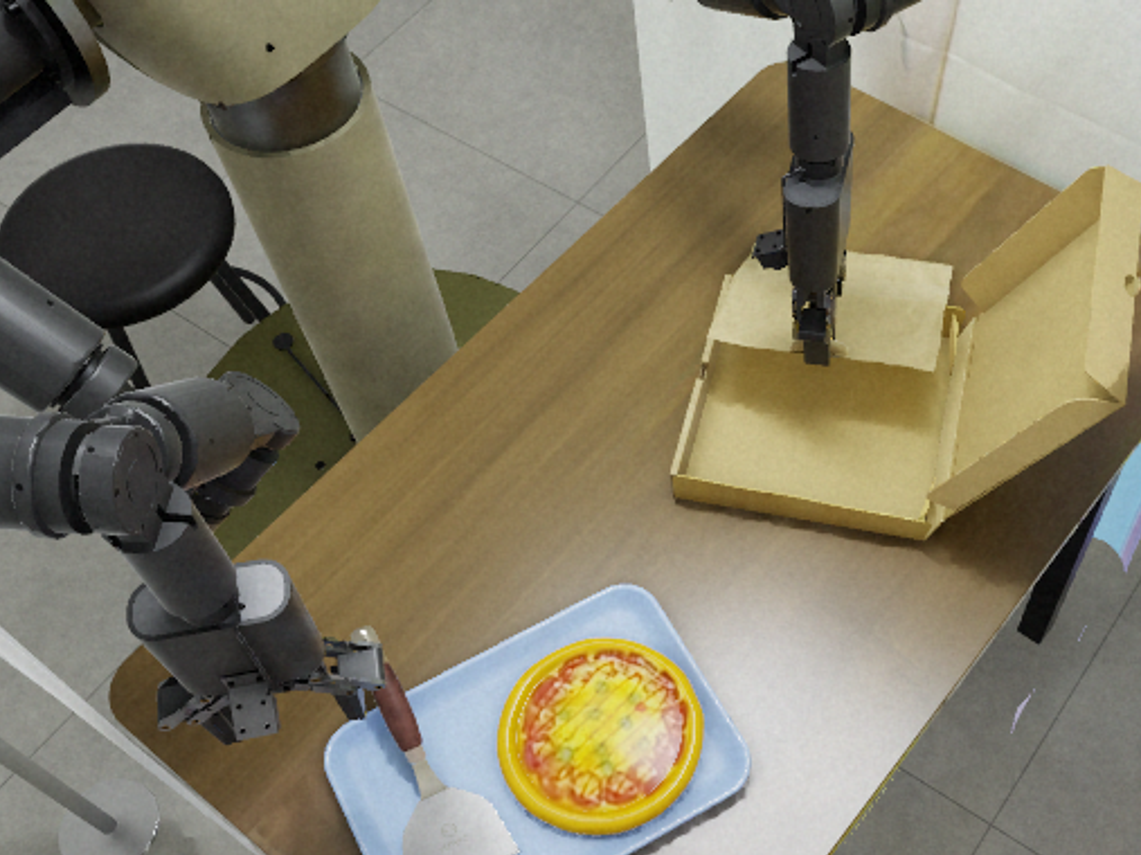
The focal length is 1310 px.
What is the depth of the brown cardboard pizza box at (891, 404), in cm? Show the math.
True size ≈ 44.0 cm
Opposite edges: (680, 499), (1136, 296)
Size in pixels = √((1136 - 680)² + (499 - 296)²) = 499 px
Depth = focal length × true size / size in pixels = 1310 × 44.0 / 499 = 115.5 cm
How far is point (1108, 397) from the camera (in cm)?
100.5
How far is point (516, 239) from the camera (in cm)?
238.4
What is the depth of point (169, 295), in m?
1.764
